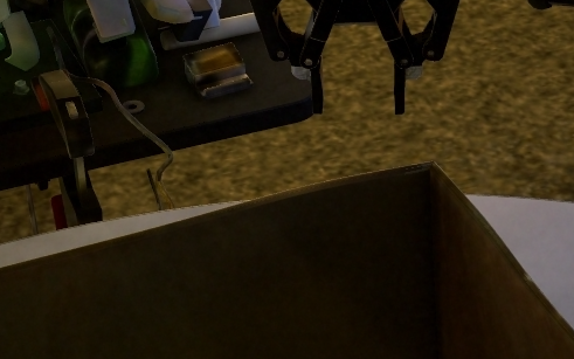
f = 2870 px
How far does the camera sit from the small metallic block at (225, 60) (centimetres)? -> Approximately 227 cm.
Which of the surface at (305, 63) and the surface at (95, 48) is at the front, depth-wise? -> The surface at (305, 63).
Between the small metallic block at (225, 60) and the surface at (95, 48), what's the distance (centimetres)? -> Approximately 10 cm.
